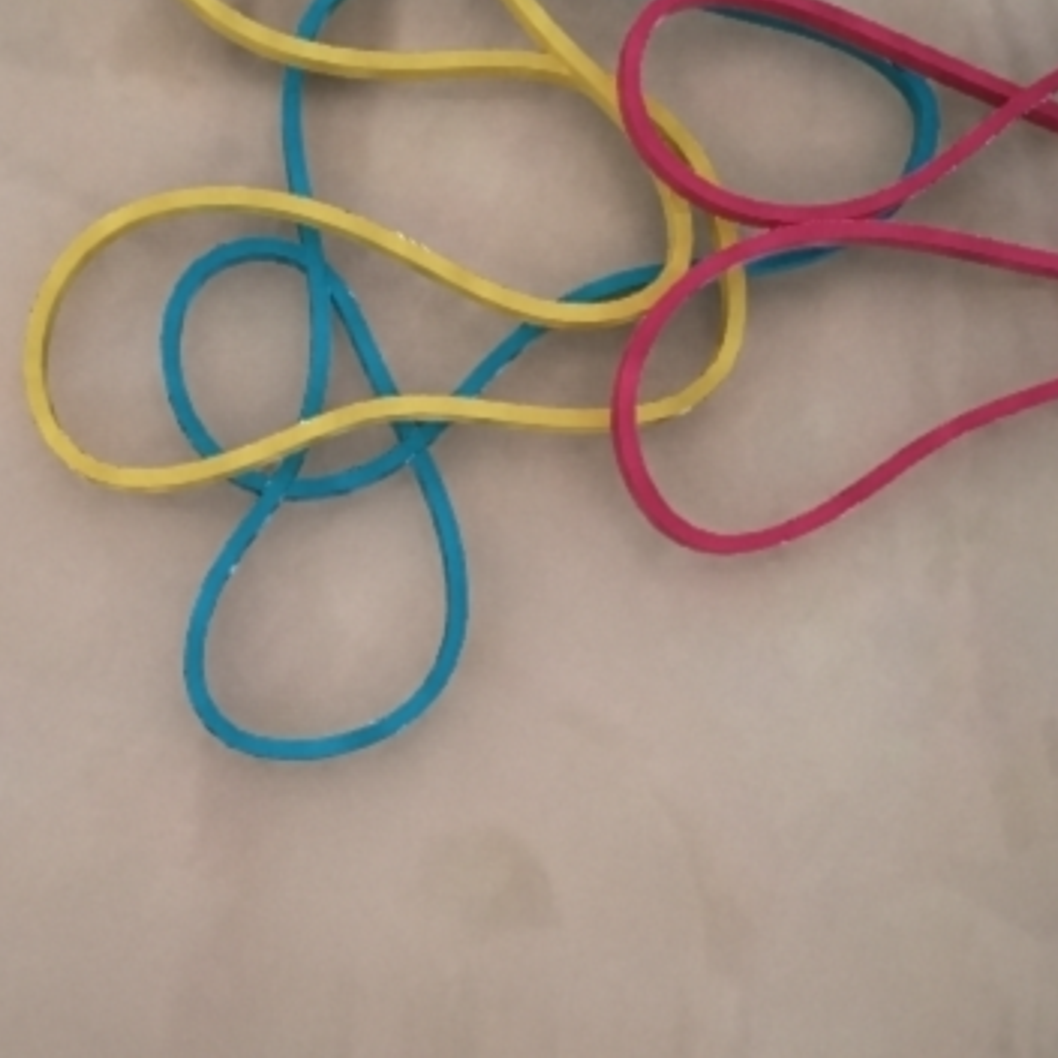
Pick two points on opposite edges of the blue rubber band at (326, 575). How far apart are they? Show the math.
Physical size ~ 2.8 cm
Edges: (326, 474), (326, 756)
Size in the image = 756 - 474 = 282 px
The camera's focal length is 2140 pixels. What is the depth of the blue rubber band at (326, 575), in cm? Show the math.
Depth = focal length * physical size / size in the image = 2140 * 2.8 / 282 = 21.2 cm
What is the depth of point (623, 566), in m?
0.220
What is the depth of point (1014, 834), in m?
0.217
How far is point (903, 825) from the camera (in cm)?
21.7
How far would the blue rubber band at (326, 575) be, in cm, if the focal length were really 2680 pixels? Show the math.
Depth = focal length * physical size / size in the image = 2680 * 2.8 / 282 = 26.6 cm
